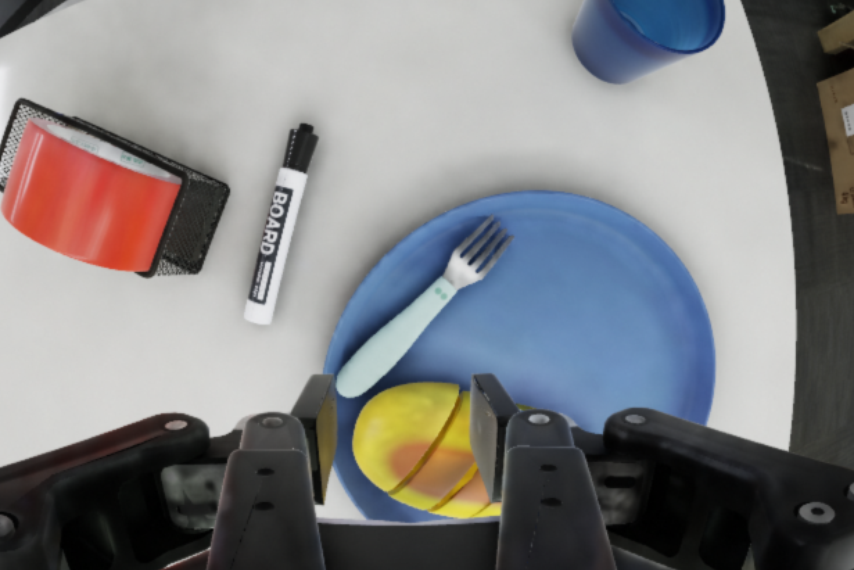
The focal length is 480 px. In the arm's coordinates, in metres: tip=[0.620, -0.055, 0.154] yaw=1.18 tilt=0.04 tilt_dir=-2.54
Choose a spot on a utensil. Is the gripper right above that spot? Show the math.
Utensil: at (390, 348)
Going straight down, the gripper lands at: (408, 325)
Error right in the image ~ -0.011 m
Error up in the image ~ -0.013 m
Image right, in the arm's axes = (cos(yaw), sin(yaw)) = (cos(1.18), sin(1.18)) = (0.381, 0.925)
Image up, in the arm's axes = (-sin(yaw), cos(yaw)) = (-0.925, 0.381)
Move = error right * image right + error up * image up = -0.011 * (0.381, 0.925) + (-0.013) * (-0.925, 0.381) = (0.008, -0.015) m
New position = tip + move = (0.620, -0.055) + (0.008, -0.015) = (0.628, -0.070) m
Distance to move = sqrt(0.008**2 + (-0.015)**2) = 0.017 m
Lined up (within 0.02 m)? 0.017 < 0.02, so yes
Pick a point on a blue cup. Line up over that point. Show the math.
Blue cup: at (649, 14)
Going straight down, the gripper lands at: (408, 325)
Error right in the image ~ 0.157 m
Error up in the image ~ 0.192 m
Image right, in the arm's axes = (cos(yaw), sin(yaw)) = (cos(1.18), sin(1.18)) = (0.381, 0.925)
Image up, in the arm's axes = (-sin(yaw), cos(yaw)) = (-0.925, 0.381)
Move = error right * image right + error up * image up = 0.157 * (0.381, 0.925) + 0.192 * (-0.925, 0.381) = (-0.118, 0.218) m
New position = tip + move = (0.620, -0.055) + (-0.118, 0.218) = (0.502, 0.163) m
Distance to move = sqrt((-0.118)**2 + 0.218**2) = 0.248 m
Lined up to begin with (within 0.02 m)? 0.248 >= 0.02, so no
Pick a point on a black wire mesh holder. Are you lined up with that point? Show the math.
Black wire mesh holder: at (114, 140)
Going straight down, the gripper lands at: (408, 325)
Error right in the image ~ -0.158 m
Error up in the image ~ 0.100 m
Image right, in the arm's axes = (cos(yaw), sin(yaw)) = (cos(1.18), sin(1.18)) = (0.381, 0.925)
Image up, in the arm's axes = (-sin(yaw), cos(yaw)) = (-0.925, 0.381)
Move = error right * image right + error up * image up = -0.158 * (0.381, 0.925) + 0.100 * (-0.925, 0.381) = (-0.153, -0.108) m
New position = tip + move = (0.620, -0.055) + (-0.153, -0.108) = (0.467, -0.163) m
Distance to move = sqrt((-0.153)**2 + (-0.108)**2) = 0.187 m
Lined up (within 0.02 m)? 0.187 >= 0.02, so no
